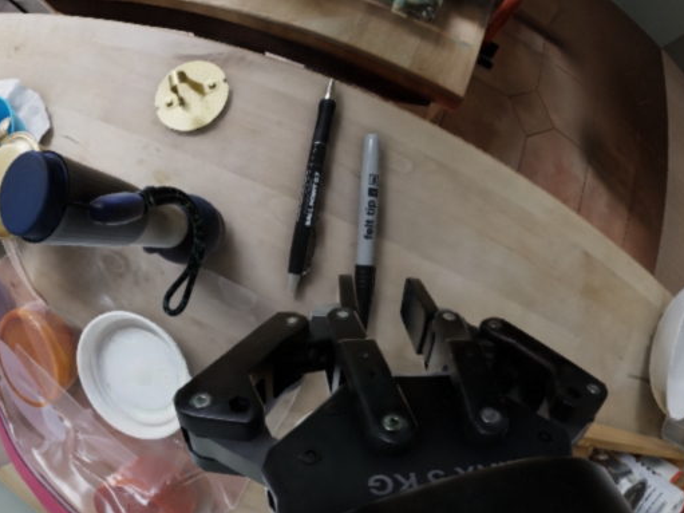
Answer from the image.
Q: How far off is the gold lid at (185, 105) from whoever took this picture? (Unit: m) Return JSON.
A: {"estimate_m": 0.206}
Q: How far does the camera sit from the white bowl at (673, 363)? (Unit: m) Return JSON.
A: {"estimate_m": 0.243}
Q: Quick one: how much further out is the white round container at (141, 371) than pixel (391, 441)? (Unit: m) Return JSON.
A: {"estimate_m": 0.137}
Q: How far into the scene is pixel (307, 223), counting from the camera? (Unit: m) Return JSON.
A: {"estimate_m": 0.207}
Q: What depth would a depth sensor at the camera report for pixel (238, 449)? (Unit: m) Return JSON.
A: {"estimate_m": 0.071}
